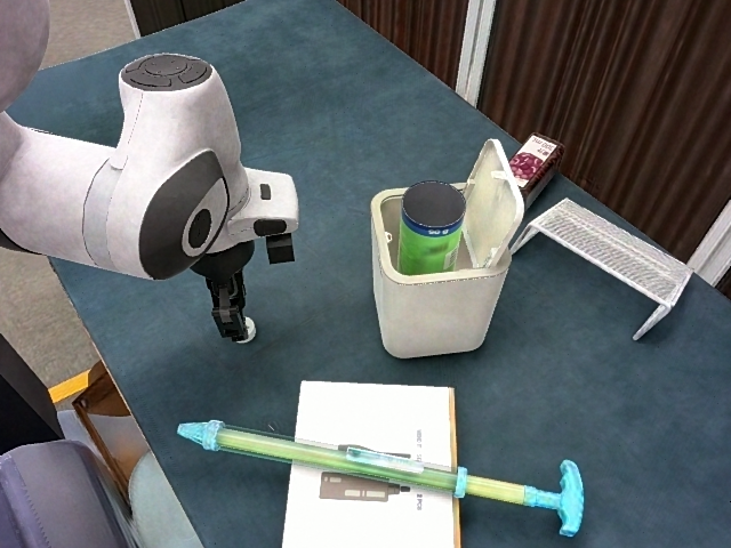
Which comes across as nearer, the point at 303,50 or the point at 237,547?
the point at 237,547

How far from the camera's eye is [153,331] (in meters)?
0.79

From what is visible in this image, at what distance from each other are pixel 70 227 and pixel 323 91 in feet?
2.33

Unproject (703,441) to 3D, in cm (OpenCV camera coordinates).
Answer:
(37.9, 18.8, 70.2)

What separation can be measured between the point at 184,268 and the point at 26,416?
604 millimetres

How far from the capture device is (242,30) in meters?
1.21

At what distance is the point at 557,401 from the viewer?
73.1cm

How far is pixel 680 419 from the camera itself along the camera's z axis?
2.354 feet

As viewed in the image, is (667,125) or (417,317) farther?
(667,125)

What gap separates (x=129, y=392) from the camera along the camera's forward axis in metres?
0.74

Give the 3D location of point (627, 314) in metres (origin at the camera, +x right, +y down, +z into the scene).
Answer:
(0.338, 0.052, 0.807)

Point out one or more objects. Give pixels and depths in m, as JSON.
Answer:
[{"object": "white mesh rack", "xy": [650, 280], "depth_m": 0.773}, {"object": "white bin", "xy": [475, 292], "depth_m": 0.663}]

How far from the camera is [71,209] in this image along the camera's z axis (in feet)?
1.49

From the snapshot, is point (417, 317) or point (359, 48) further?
point (359, 48)

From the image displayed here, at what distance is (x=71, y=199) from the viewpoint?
0.45m

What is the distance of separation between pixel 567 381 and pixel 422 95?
0.57 m

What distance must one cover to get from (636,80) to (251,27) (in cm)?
71.2

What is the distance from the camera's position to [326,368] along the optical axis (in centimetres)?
75.7
